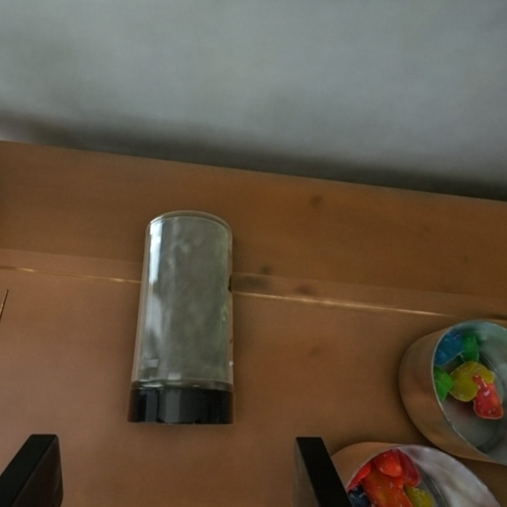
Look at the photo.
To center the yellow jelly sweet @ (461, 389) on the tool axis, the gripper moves 13.3 cm right and 1.9 cm down.
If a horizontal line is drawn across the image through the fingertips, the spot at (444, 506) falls below it.
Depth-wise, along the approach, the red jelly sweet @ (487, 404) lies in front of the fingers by 6.7 cm.
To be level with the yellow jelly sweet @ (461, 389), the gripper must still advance 7.1 cm.
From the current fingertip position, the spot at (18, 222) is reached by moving 9.6 cm left, 6.1 cm up and 10.5 cm forward.
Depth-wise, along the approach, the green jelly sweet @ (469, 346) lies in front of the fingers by 7.9 cm.
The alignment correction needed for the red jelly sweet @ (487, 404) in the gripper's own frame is 14.4 cm right and 2.4 cm down.
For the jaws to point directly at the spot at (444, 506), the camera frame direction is down.
